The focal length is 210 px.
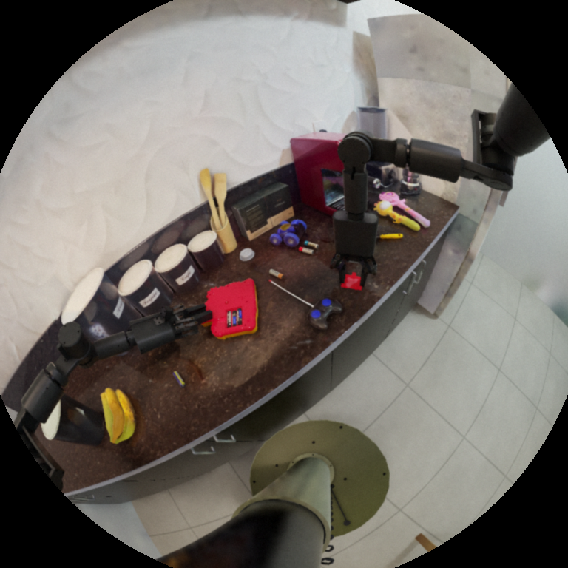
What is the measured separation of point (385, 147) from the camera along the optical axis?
0.288 meters

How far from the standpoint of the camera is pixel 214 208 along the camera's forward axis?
66.1 centimetres

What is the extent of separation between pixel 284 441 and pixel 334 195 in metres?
1.040

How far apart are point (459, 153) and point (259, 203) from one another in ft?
2.072

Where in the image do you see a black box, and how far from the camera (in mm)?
(249, 215), 716 mm

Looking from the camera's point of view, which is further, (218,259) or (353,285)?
(218,259)

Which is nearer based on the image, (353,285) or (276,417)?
(353,285)

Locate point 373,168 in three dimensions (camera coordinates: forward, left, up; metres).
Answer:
(0.861, -0.443, 0.570)

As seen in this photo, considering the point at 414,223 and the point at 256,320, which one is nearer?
the point at 256,320

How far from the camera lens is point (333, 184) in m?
0.739

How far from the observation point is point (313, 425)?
0.738 metres

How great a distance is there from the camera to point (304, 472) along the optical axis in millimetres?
371

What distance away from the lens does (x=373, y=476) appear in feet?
1.734

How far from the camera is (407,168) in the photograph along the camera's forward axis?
0.752 metres

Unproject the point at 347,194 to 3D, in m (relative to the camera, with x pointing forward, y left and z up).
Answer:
(0.356, -0.118, 0.168)

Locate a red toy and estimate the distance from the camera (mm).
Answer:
(242,296), 566 mm

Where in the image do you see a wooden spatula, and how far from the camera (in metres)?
(222, 186), 0.644 metres

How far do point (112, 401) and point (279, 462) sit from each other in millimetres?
677

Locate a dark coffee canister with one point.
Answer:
(184, 282)

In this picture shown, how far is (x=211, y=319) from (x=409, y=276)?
2.277 feet

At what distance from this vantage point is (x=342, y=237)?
43.6 cm
